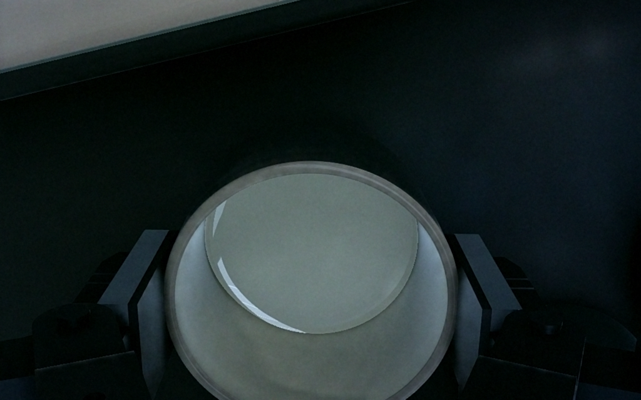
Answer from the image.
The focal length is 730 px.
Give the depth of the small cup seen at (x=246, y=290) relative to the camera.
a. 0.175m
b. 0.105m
a. 0.175m
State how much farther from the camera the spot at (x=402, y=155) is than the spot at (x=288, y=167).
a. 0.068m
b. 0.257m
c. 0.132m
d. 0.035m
a. 0.068m
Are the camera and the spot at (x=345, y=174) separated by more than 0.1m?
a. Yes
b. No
a. Yes
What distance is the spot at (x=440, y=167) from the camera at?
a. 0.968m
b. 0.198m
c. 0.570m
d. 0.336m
b. 0.198m
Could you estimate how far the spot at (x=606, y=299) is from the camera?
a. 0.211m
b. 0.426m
a. 0.211m
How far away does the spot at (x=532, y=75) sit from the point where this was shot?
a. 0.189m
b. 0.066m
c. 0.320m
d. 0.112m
a. 0.189m
